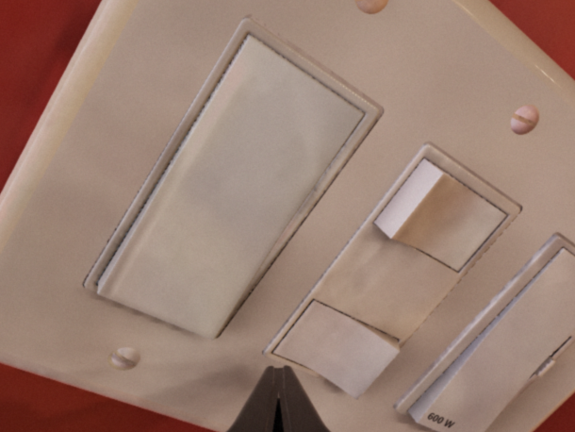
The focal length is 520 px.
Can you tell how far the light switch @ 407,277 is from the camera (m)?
About 0.126 metres.
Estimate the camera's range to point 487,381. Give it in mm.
About 145 millimetres.
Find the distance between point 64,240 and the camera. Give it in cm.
About 10.5 centimetres.
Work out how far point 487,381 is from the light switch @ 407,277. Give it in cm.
About 4.5 centimetres.
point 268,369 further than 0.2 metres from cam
No.
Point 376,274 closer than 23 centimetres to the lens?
Yes.
